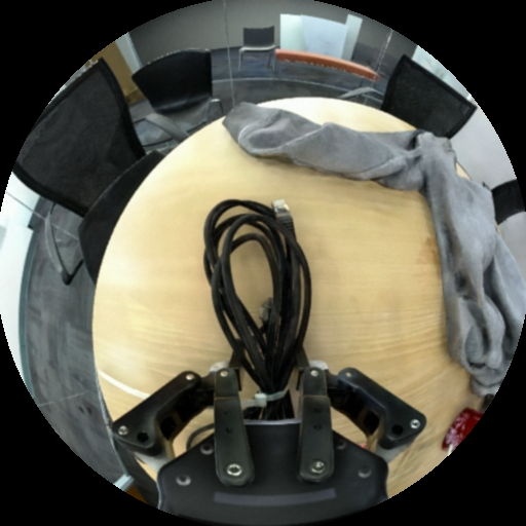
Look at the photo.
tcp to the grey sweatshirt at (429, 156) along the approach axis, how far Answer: Counting only the direction the gripper points, the grey sweatshirt at (429, 156) is ahead of the jaw tips by 2.4 in.
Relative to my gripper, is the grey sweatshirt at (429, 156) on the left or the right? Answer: The side of the gripper that the grey sweatshirt at (429, 156) is on is the right.
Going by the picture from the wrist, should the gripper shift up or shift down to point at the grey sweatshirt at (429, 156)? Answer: In the wrist camera image, pointing straight at the grey sweatshirt at (429, 156) requires the gripper to move up.
